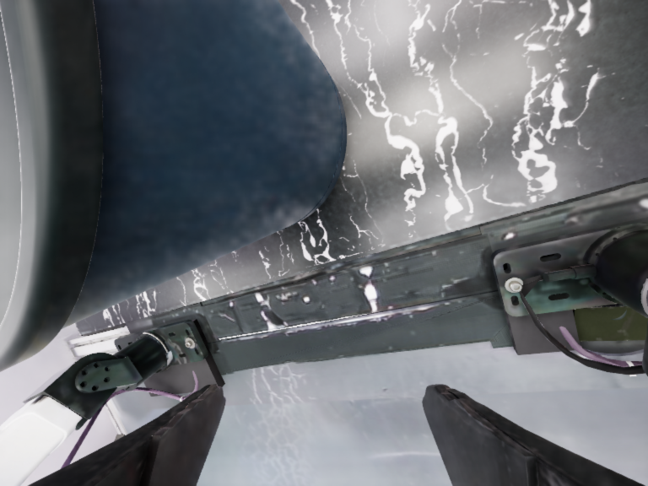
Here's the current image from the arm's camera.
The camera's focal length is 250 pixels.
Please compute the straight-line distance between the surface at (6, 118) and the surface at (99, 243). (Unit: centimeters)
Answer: 4.1 centimeters or so.
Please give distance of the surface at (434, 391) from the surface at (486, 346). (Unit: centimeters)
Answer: Approximately 24.7 centimeters.
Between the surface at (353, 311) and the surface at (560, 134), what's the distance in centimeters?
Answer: Close to 27.7 centimeters.
